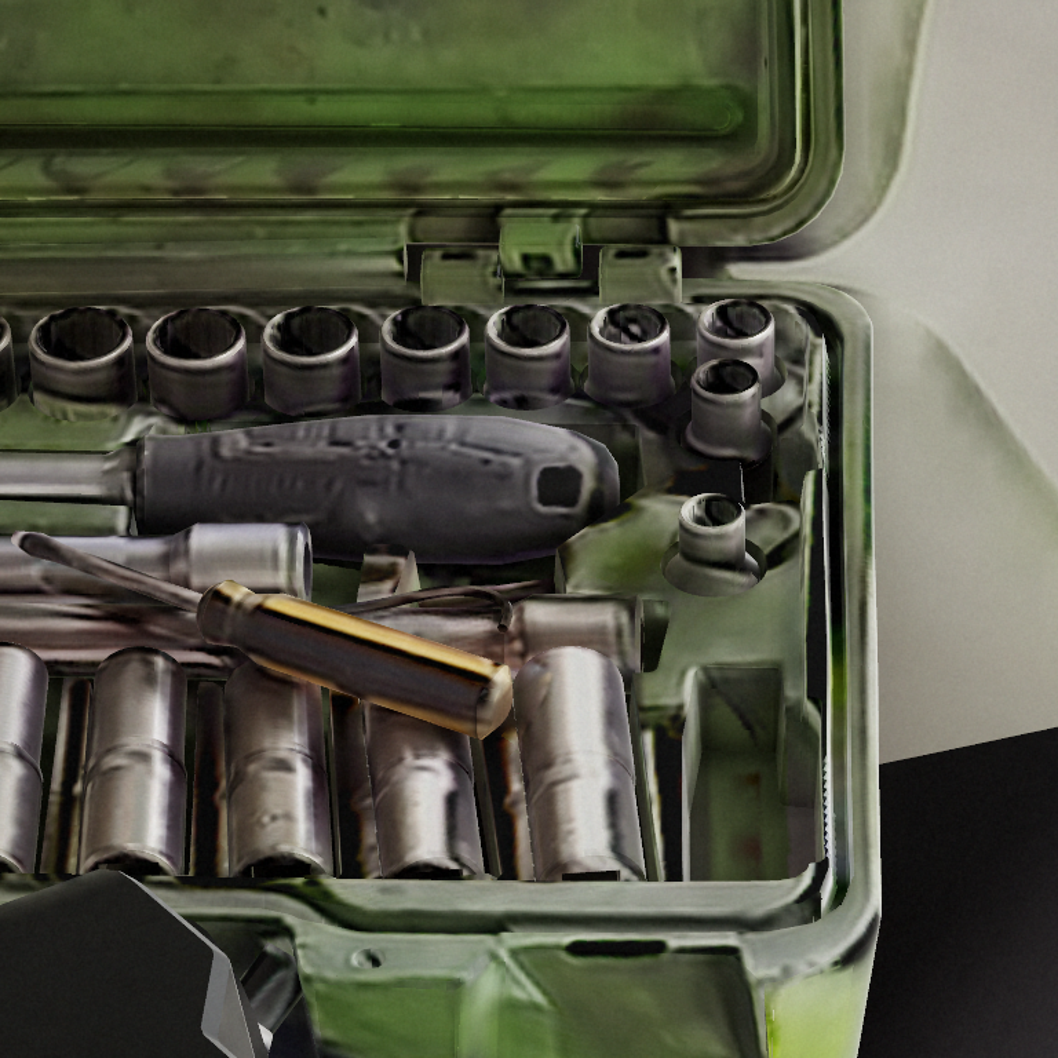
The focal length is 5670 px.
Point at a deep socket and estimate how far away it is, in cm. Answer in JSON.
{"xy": [154, 728], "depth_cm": 125.9}
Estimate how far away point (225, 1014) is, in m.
0.773
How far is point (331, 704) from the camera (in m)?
1.275
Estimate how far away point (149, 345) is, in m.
1.361
